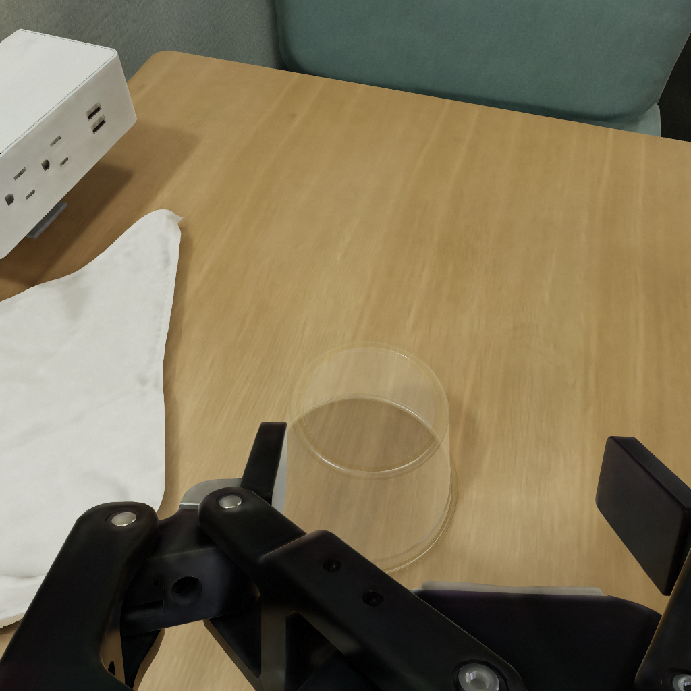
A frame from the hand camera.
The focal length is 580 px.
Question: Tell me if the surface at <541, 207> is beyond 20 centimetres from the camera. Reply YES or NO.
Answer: YES

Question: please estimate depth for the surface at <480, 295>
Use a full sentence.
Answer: The surface at <480, 295> sits 34 centimetres from the camera.

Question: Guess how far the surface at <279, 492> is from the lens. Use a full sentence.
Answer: The surface at <279, 492> lies at roughly 14 centimetres from the camera.

